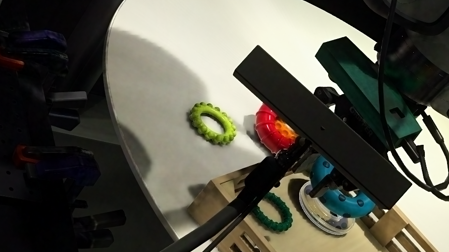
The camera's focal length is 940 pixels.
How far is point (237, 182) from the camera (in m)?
1.106
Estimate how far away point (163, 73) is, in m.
1.265
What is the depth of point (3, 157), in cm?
112.4
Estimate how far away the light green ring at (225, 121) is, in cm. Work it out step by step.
True size ≈ 6.7 cm
Edges: (193, 107), (233, 139)
Size in the image = √((233 − 193)² + (139 − 107)²) = 51 px
Depth = focal length × true size / size in the image = 940 × 6.7 / 51 = 123.5 cm
